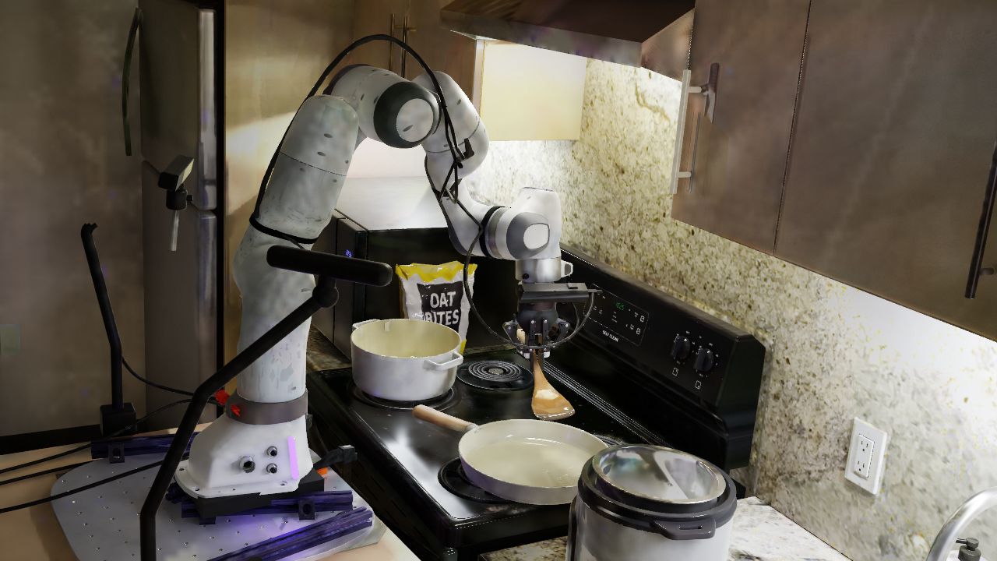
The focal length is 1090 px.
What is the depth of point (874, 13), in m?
1.44
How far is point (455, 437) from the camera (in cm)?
220.3
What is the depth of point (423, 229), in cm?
266.7
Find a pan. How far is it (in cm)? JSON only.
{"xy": [519, 464], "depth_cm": 204.2}
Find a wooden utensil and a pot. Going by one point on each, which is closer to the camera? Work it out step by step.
Wooden utensil: pixel (542, 404), depth ≈ 205.2 cm
Pot: pixel (427, 370), depth ≈ 230.4 cm
Depths: 205.2 < 230.4
Closer to the camera: wooden utensil
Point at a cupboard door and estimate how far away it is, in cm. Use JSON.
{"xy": [735, 44], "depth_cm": 168.8}
